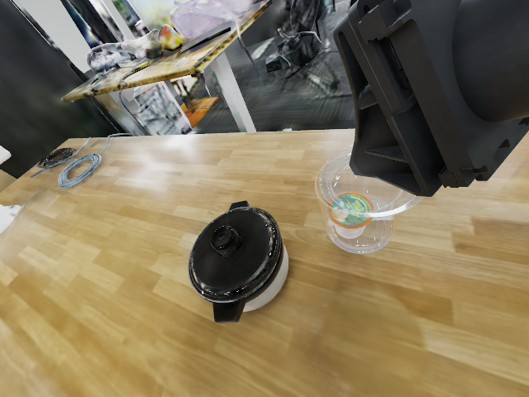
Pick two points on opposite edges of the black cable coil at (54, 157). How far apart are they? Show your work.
Real size ≈ 15.4 cm
Edges: (37, 166), (72, 148)
Apparent size = √((72 − 37)² + (166 − 148)²) = 39 px
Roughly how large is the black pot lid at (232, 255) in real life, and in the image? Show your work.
Real size ≈ 12.1 cm
Edges: (197, 291), (272, 216)
Apparent size = √((272 − 197)² + (291 − 216)²) = 106 px
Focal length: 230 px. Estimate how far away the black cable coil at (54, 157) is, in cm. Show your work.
Distance = focal length × real size / apparent size = 230 × 15.4 / 39 = 90.8 cm
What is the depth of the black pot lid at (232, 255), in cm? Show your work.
Distance = focal length × real size / apparent size = 230 × 12.1 / 106 = 26.3 cm
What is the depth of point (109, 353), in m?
0.31
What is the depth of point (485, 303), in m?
0.22
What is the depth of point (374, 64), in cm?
9.9
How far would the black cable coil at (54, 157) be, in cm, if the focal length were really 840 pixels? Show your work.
Distance = focal length × real size / apparent size = 840 × 15.4 / 39 = 331.7 cm
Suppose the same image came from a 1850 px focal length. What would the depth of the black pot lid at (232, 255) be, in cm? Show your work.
Distance = focal length × real size / apparent size = 1850 × 12.1 / 106 = 211.2 cm
